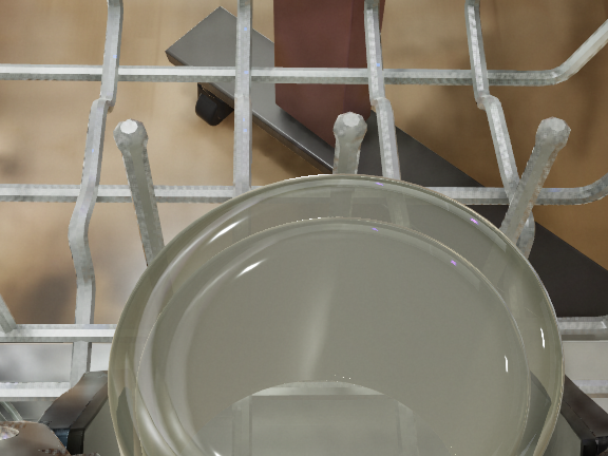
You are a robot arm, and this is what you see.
Can you see whether the spot at <600, 367> or the spot at <511, 158> is farther from the camera?
The spot at <600, 367>
What's the additional depth of the spot at <384, 159> compared with the spot at <83, 438>? Report lengths in m.
0.136 m
what is distance of the spot at <174, 34> to the camera
Report lengths in m.
1.045 m
How far apart are the spot at <384, 159> and the spot at <231, 35> in real space, point to point? Report lengths in m.
0.718 m
What's the range from the camera to the spot at <231, 35>? Report lengths in m.
0.942 m
